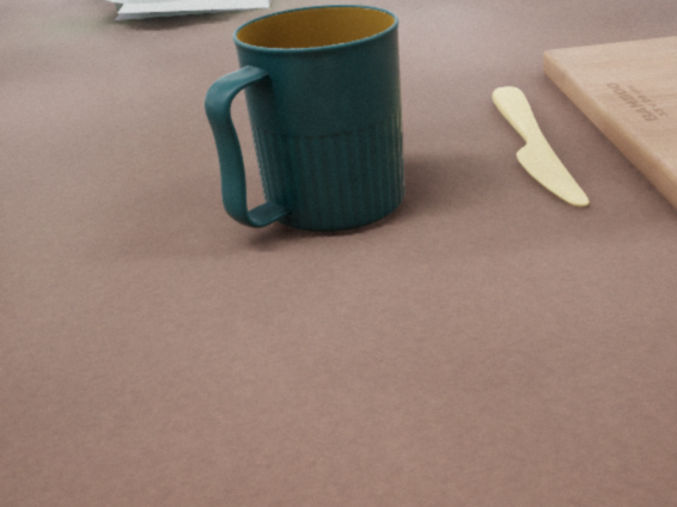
Question: distance from camera to the wooden cutting board? Use centimetres. Return JSON.
Answer: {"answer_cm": 47.2}

Question: Is the breadth of the teal cup smaller than 4 centimetres? Return JSON.
Answer: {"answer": false}

Question: between the yellow knife and the teal cup which is further from camera
Return JSON.
Answer: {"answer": "yellow knife"}

Question: Could you tell me how far apart the yellow knife at pixel (504, 98) and the teal cup at pixel (287, 60) really are? Use centimetres. Return JSON.
Answer: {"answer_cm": 21.6}

